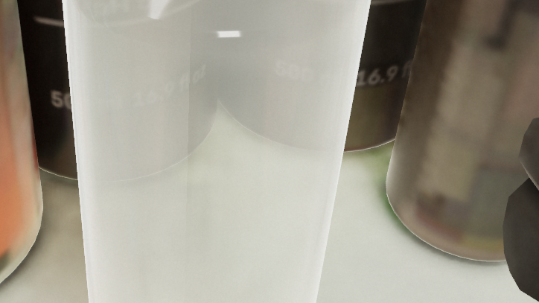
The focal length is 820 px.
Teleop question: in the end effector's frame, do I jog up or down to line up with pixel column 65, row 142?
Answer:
down
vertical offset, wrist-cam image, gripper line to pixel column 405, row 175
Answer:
down by 60 millimetres
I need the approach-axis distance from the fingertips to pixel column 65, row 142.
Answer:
110 millimetres
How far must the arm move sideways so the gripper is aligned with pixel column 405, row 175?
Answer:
right by 52 millimetres
